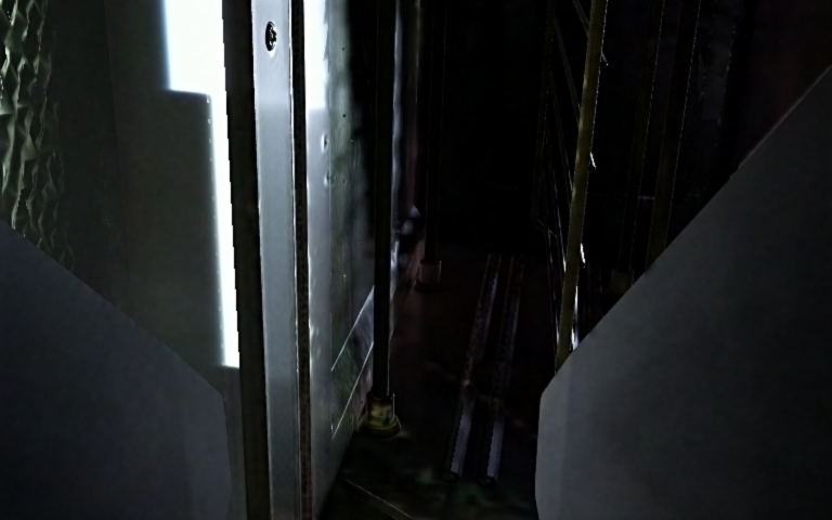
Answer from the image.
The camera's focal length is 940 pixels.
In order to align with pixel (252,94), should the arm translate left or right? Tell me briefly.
That's left.
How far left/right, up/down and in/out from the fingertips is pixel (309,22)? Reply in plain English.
25 mm to the left, 11 mm up and 174 mm forward, gripper frame.
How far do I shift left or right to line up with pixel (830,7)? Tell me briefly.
155 mm to the right, more or less.
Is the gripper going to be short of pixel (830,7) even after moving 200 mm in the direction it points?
Yes
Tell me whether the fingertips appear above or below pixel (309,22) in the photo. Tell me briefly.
In the photo, the fingertips are below pixel (309,22).
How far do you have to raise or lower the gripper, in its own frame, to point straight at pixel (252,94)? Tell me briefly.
About 1 mm up.
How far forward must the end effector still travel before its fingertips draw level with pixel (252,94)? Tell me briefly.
About 135 mm, forward only.
